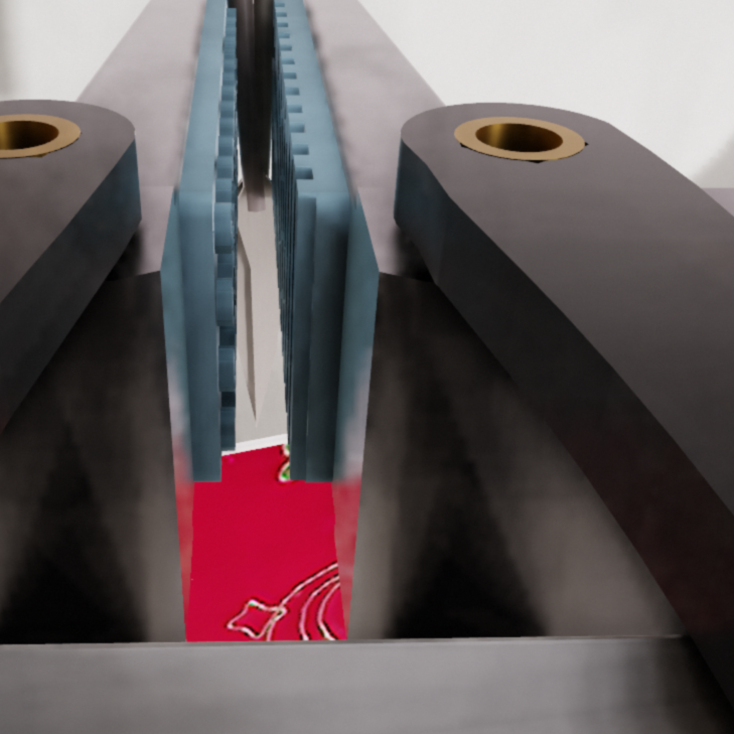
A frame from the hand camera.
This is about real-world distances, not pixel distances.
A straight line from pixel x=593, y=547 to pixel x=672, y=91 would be 16 cm long.
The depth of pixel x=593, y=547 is 5 cm.
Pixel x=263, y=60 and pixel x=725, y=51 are 12 cm apart.
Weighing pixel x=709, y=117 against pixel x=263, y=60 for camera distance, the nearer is pixel x=263, y=60.
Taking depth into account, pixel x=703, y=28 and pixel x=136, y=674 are 19 cm apart.
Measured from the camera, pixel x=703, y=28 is 18 cm away.
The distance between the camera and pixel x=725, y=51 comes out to 19 cm.
